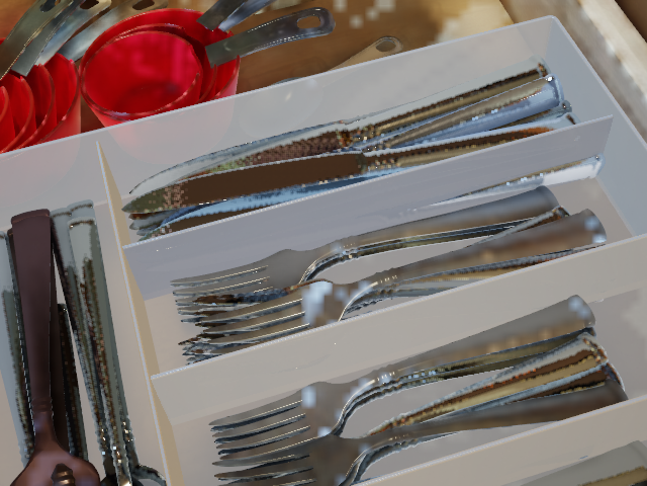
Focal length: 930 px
Prompt: What's the depth to the dinner fork at 541,199?
[A] 13.1 cm
[B] 24.6 cm
[C] 46.5 cm
Response: C

Prompt: Could you estimate how far the table knife at 286,174 is from the camera?
[A] 12.2 cm
[B] 23.7 cm
[C] 45.9 cm
Response: C

Prompt: The forks at 556,323 and the surface at 50,24: which of them is farther from the lens?
[A] the forks at 556,323
[B] the surface at 50,24
Response: B

Prompt: i need the depth for the serving utensils at 34,278
[A] 23.9 cm
[B] 13.0 cm
[C] 81.7 cm
[D] 44.2 cm
Response: D

Prompt: How far away does the red measuring cups at 150,80 sit from the point where this was shot?
[A] 75.0 cm
[B] 52.4 cm
Response: B

Prompt: Less than 20 cm between the lens and the surface at 549,228?
[A] Yes
[B] No
Response: B

Prompt: For this image, determine the depth of the surface at 333,384.
[A] 20.0 cm
[B] 40.0 cm
Response: B

Prompt: i need the depth for the surface at 450,136
[A] 48.6 cm
[B] 71.0 cm
[C] 103.8 cm
[D] 151.7 cm
Response: A

